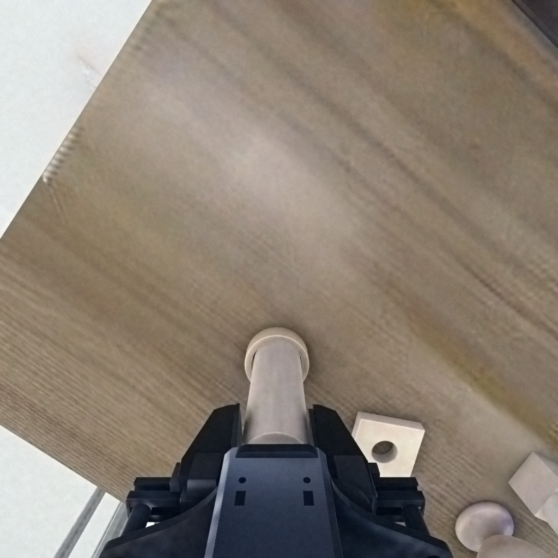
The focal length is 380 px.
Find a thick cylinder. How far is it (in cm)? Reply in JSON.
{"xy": [274, 374], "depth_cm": 19.2}
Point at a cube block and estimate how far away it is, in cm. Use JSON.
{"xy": [538, 489], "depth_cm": 25.3}
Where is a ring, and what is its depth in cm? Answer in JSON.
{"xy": [302, 350], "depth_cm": 23.6}
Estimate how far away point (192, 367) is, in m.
0.255
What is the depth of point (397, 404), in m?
0.262
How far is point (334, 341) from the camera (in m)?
0.251
